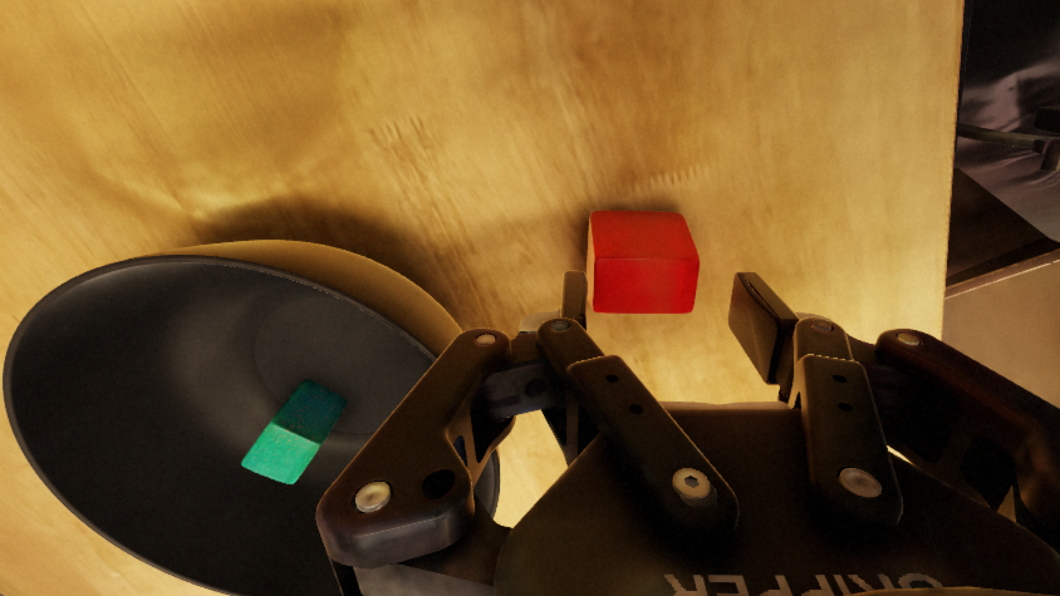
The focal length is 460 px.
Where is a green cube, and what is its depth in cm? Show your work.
Pixel: (273, 459)
Endpoints: (273, 418), (318, 449)
Span in pixels = √((318 − 273)² + (449 − 418)²) = 55 px
Physical span ≈ 2.3 cm
Depth = focal length × physical span ÷ span in pixels = 460 × 2.3 ÷ 55 = 19.2 cm
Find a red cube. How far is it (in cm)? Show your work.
Pixel: (651, 260)
Endpoints: (586, 262), (699, 262)
Span in pixels = 699 − 586 = 113 px
Physical span ≈ 4.6 cm
Depth = focal length × physical span ÷ span in pixels = 460 × 4.6 ÷ 113 = 18.7 cm
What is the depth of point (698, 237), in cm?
20.2
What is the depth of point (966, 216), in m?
0.653
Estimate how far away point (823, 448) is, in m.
0.075
